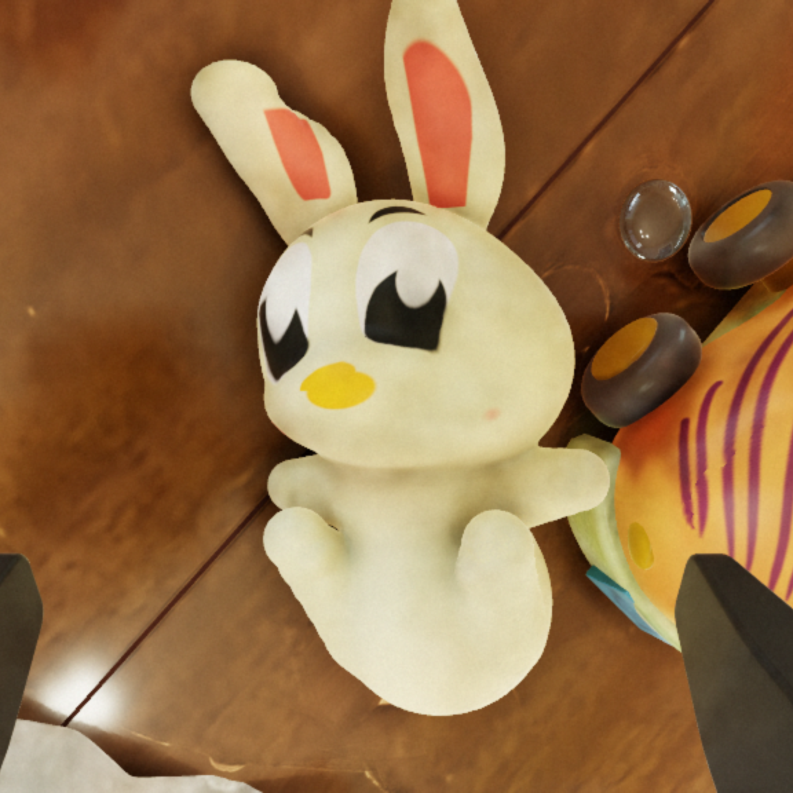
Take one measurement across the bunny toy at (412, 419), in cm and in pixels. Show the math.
Actual span ≈ 11.3 cm
Opposite edges: (337, 140), (489, 704)
Span in pixels = √((489 − 337)² + (704 − 140)²) = 584 px
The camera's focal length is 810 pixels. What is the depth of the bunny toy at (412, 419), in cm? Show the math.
Depth = focal length × actual span / span in pixels = 810 × 11.3 / 584 = 15.7 cm
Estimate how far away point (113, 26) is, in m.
0.16
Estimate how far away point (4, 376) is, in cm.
16.4
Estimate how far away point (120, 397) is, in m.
0.17
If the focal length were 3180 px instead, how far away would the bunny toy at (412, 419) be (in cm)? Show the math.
Depth = focal length × actual span / span in pixels = 3180 × 11.3 / 584 = 61.5 cm
